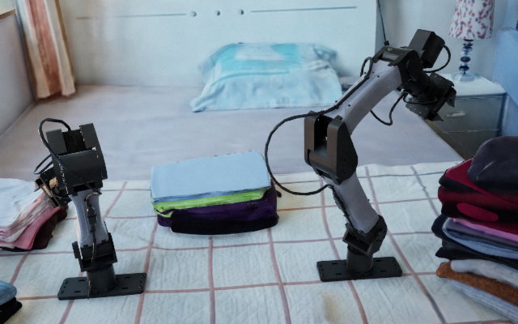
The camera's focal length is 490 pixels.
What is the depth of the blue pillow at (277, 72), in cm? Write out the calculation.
Actual size ≈ 71.5 cm
Endpoints: (201, 76), (338, 70)
Size in pixels = √((338 − 201)² + (76 − 70)²) = 137 px
Distance = focal length × actual size / size in pixels = 490 × 71.5 / 137 = 255.7 cm
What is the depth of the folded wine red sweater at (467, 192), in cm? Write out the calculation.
Actual size ≈ 17.7 cm
Endpoints: (446, 170), (506, 232)
Size in pixels = √((506 − 446)² + (232 − 170)²) = 86 px
Distance = focal length × actual size / size in pixels = 490 × 17.7 / 86 = 100.8 cm
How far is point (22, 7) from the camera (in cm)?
223.9
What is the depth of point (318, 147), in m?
0.977
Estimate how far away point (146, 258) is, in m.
1.260
